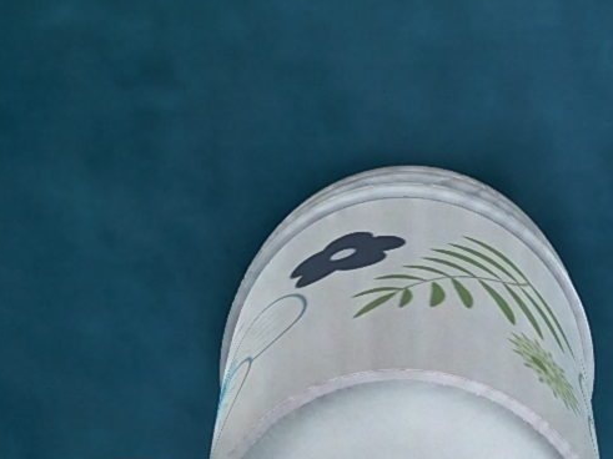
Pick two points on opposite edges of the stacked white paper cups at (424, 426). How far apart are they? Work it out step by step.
Real span: about 5.1 cm
Edge pixels: (215, 426), (594, 426)
Span in the image = 594 - 215 = 379 px
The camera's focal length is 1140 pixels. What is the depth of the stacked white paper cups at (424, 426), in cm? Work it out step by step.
Distance from the camera = focal length * real span / span in the image = 1140 * 5.1 / 379 = 15.3 cm
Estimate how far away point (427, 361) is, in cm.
13.9
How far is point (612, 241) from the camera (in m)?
0.235
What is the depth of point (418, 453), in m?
0.143
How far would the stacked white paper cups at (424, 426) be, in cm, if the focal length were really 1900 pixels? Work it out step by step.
Distance from the camera = focal length * real span / span in the image = 1900 * 5.1 / 379 = 25.6 cm
